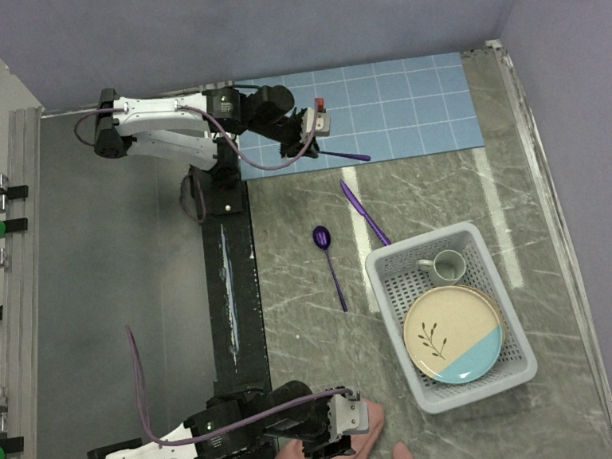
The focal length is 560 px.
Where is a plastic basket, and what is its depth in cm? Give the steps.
Location: (432, 395)
Opposite edges: (417, 235), (482, 398)
Apparent size = sqrt((482 - 417)^2 + (398 - 235)^2) = 175 px
Physical size ≈ 36.2 cm
Distance = focal length * physical size / apparent size = 560 * 36.2 / 175 = 115.8 cm
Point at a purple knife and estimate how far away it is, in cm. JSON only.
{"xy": [384, 240], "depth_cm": 135.6}
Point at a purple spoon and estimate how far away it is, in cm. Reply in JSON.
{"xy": [322, 240], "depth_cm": 136.4}
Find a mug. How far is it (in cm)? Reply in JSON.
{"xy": [442, 275], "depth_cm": 131.8}
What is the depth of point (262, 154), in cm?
144.5
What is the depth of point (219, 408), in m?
0.787
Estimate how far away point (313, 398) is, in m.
0.763
